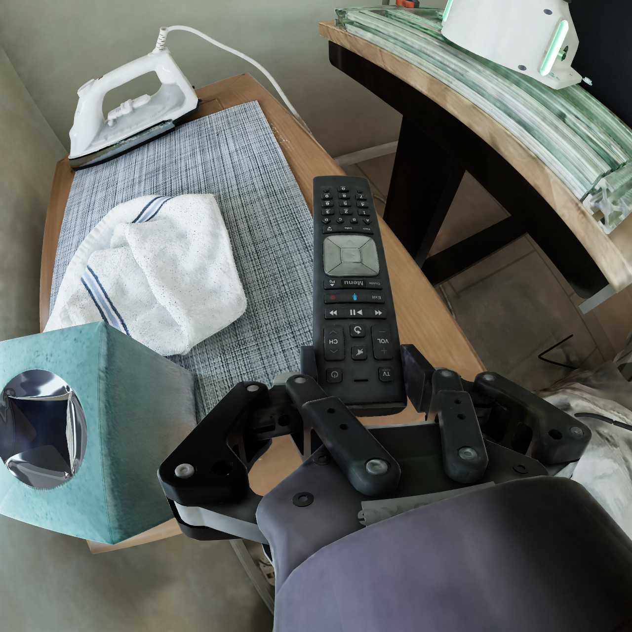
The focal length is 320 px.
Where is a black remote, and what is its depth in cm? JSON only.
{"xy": [353, 271], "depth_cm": 18.7}
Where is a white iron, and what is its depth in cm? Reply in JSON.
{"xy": [140, 113], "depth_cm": 36.2}
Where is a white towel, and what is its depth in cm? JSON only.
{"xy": [172, 253], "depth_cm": 27.0}
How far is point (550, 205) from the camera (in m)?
0.241
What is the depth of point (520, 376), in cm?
83.8
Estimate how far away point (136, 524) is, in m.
0.118
